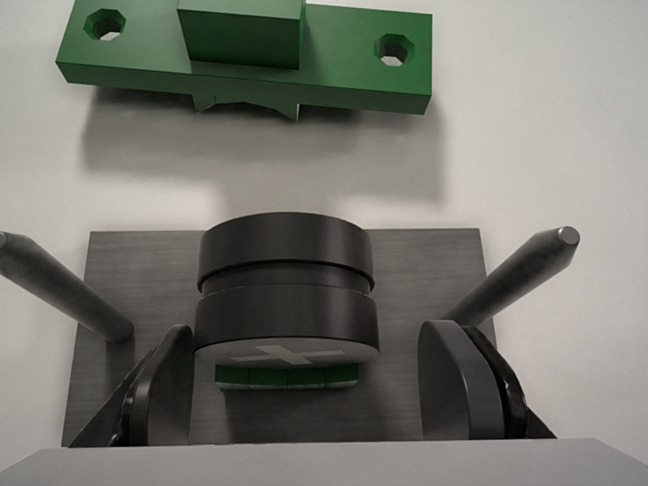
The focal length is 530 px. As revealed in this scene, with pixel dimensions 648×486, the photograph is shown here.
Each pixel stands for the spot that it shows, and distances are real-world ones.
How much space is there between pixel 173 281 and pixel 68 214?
5.2cm

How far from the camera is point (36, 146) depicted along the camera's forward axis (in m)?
0.20

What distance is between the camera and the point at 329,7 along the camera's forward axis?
204 millimetres

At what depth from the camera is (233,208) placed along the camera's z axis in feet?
0.65

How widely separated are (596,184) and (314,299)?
0.14 meters

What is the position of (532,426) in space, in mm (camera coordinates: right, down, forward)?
(43, 37, 111)

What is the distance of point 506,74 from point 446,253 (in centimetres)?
9.2

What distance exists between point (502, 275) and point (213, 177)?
0.389 feet

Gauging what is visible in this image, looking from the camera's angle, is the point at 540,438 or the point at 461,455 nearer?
the point at 461,455

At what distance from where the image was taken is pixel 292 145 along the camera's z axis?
0.687 ft

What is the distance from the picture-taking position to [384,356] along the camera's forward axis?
172 millimetres

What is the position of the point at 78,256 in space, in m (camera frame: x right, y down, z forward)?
(-0.088, 0.005, 0.188)

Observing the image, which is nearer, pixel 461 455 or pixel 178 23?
pixel 461 455

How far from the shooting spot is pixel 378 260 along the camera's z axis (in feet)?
0.60

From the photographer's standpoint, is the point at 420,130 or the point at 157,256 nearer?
the point at 157,256

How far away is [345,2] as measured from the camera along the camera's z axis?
0.24 meters

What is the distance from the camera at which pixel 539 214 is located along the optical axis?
0.671 ft
